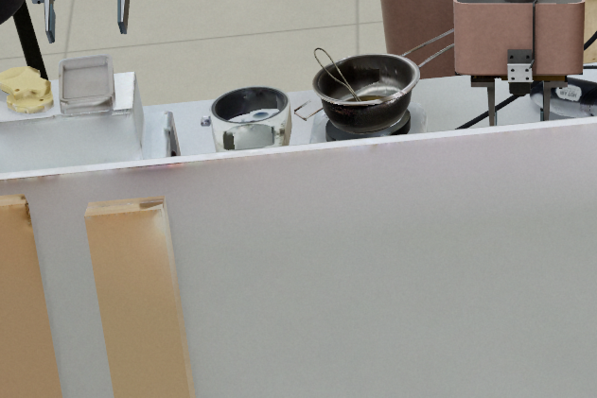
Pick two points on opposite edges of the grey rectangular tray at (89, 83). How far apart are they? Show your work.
Physical size ≈ 6.4 cm
Edge pixels: (58, 87), (114, 81)
Size in the image = sqrt((114 - 58)^2 + (87 - 81)^2) = 56 px
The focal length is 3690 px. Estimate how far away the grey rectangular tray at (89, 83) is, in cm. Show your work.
Distance = focal length * physical size / size in the image = 3690 * 6.4 / 56 = 421.7 cm
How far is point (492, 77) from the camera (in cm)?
416.7
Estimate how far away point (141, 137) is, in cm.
428.8
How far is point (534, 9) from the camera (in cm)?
412.7
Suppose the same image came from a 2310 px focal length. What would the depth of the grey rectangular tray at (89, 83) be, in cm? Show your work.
Distance = focal length * physical size / size in the image = 2310 * 6.4 / 56 = 264.0 cm
